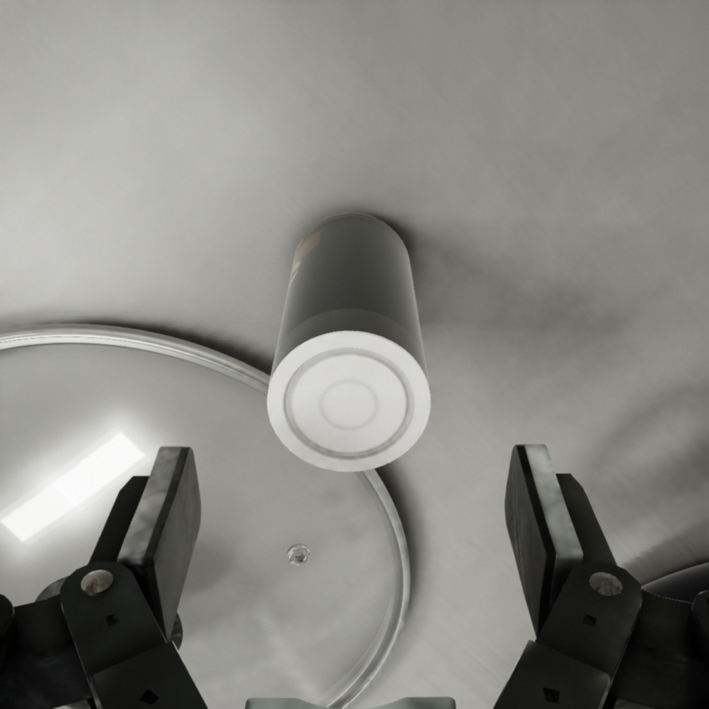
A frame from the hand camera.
Question: does the dark cylindrical container seen at (377,275) exceed 3.9 inches in distance from the camera
Answer: Yep

Question: So how much further back is the point at (531,84) than the point at (370,442), then (inches)?
Answer: Looks like 1.8 inches.

Question: Check which of the point at (494,640) and the point at (32,228) is farther from the camera.
Answer: The point at (494,640) is more distant.

